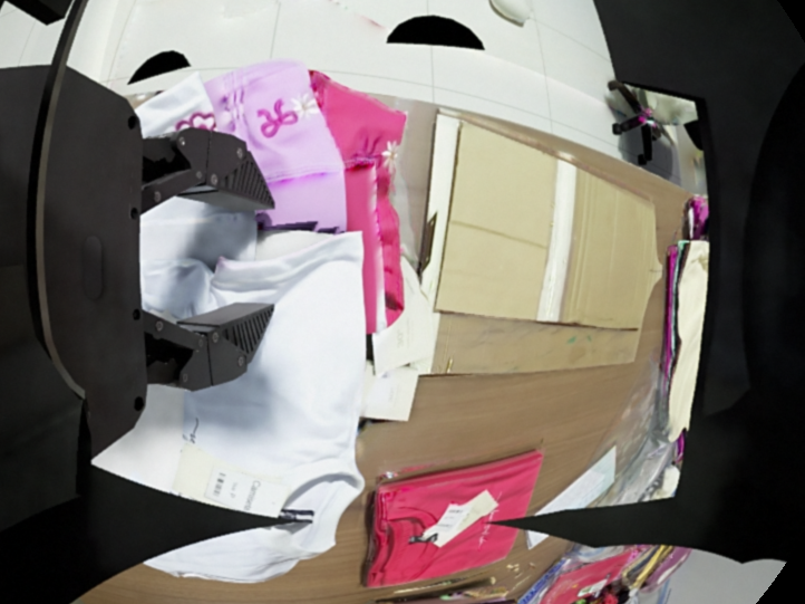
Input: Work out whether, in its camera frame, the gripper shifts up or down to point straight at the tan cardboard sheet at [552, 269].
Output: down
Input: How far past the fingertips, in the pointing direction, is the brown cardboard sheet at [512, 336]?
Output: about 155mm
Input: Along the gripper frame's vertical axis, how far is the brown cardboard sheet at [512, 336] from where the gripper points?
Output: down by 87mm
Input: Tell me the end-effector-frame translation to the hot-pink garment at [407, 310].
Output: right by 94mm, down by 50mm and forward by 105mm
